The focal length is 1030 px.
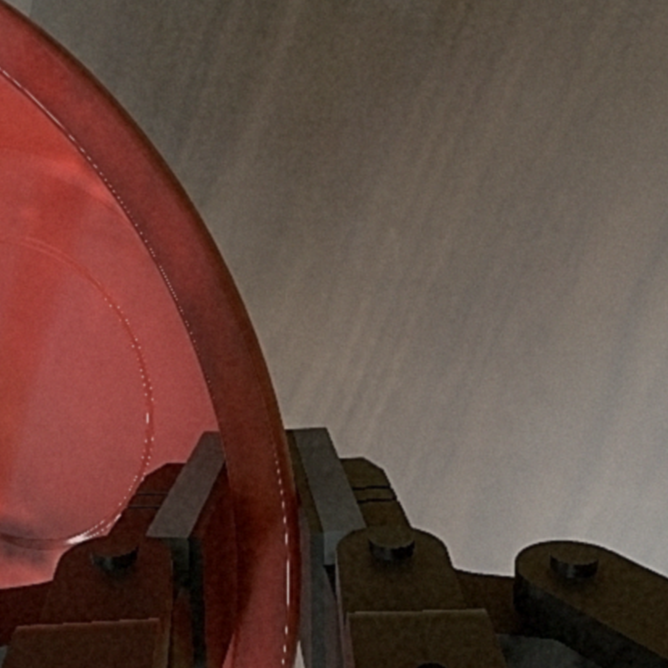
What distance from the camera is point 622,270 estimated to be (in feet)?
0.801

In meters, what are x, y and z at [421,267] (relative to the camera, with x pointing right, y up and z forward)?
(0.022, 0.017, 0.263)

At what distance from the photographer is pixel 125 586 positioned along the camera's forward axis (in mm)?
106

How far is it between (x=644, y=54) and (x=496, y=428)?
0.321 feet

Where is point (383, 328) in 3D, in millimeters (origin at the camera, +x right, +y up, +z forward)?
(13, 2, 271)

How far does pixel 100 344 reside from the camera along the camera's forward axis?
194 millimetres

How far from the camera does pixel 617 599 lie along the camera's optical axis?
10.3 cm

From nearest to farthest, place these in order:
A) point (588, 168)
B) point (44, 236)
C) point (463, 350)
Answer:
point (44, 236) < point (588, 168) < point (463, 350)

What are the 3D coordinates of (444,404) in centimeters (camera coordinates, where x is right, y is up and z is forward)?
(2.8, -1.8, 27.0)

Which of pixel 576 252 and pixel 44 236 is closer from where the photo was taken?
pixel 44 236

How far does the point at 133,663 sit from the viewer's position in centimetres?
8.4

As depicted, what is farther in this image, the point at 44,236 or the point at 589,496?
the point at 589,496

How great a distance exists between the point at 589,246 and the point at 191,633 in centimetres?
15.7

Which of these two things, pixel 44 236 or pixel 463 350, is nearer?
pixel 44 236

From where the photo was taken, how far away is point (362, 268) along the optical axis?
10.59 inches

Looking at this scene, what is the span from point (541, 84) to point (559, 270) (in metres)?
0.044

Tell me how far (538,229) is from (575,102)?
0.103 feet

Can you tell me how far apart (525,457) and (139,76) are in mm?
145

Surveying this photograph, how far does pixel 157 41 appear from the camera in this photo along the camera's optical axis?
0.903 feet

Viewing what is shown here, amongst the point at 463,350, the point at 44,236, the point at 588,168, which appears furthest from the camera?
the point at 463,350

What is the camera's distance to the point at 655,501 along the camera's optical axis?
0.837ft

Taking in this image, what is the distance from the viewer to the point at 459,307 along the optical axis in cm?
26.2
